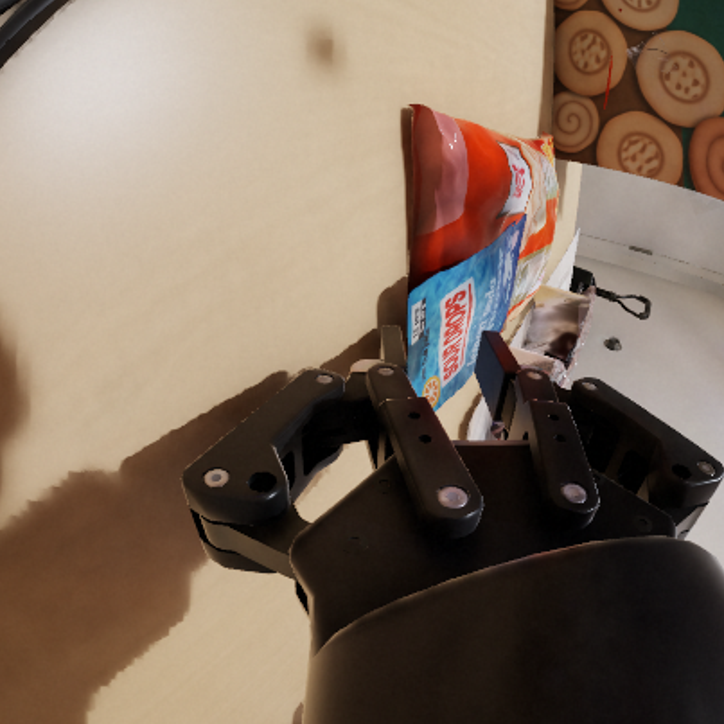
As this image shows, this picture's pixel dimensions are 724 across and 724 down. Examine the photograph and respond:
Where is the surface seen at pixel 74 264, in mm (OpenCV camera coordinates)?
(-58, -19, 67)

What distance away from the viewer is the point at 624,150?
0.880 feet

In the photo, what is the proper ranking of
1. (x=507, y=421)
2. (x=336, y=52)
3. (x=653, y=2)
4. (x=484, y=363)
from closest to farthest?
1. (x=336, y=52)
2. (x=507, y=421)
3. (x=484, y=363)
4. (x=653, y=2)

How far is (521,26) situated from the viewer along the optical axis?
0.635 ft

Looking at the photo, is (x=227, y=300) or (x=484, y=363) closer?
(x=227, y=300)

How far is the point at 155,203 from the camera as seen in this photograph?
77 millimetres

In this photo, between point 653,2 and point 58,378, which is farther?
point 653,2

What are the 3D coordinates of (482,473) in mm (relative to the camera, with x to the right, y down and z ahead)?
(27, 25, 87)

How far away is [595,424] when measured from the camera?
4.87 inches

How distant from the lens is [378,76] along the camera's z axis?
4.56 inches

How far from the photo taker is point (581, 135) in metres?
0.286

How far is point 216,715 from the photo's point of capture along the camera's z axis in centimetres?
16.0

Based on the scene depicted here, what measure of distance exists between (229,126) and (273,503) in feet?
0.282

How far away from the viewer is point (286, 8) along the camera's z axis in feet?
0.258

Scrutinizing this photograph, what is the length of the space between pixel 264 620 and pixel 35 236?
0.187 meters

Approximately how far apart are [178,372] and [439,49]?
161 mm

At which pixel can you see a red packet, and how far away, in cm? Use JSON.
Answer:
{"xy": [469, 189], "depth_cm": 15.2}

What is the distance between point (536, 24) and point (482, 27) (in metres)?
0.118
